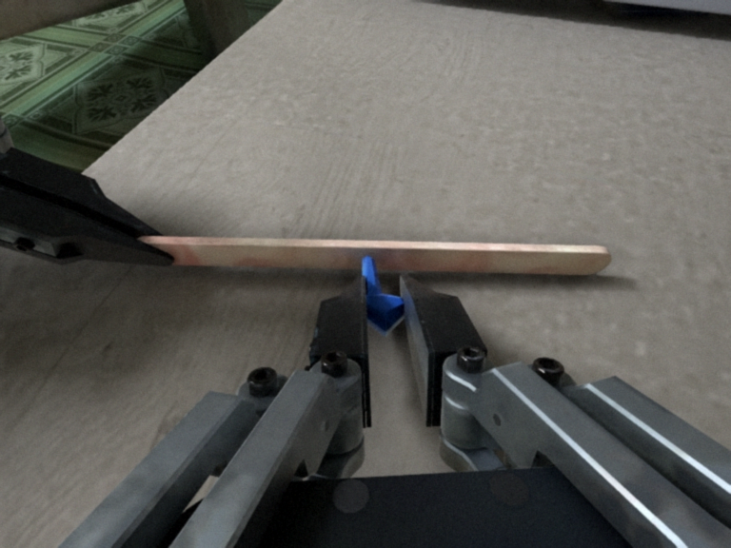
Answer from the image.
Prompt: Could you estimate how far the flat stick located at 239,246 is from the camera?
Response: ~14.1 centimetres.

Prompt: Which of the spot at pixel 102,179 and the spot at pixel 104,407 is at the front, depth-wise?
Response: The spot at pixel 104,407.

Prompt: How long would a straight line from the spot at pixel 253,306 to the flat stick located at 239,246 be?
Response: ~2.4 centimetres.

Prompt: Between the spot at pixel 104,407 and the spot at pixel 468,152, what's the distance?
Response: ~19.1 centimetres.

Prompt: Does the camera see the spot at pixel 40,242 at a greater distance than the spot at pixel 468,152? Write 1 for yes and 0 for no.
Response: 0

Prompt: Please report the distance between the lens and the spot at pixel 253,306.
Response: ~14.7 centimetres.

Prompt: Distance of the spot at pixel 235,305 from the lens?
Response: ~14.7 centimetres.

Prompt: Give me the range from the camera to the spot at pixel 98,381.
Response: ~13.1 centimetres.

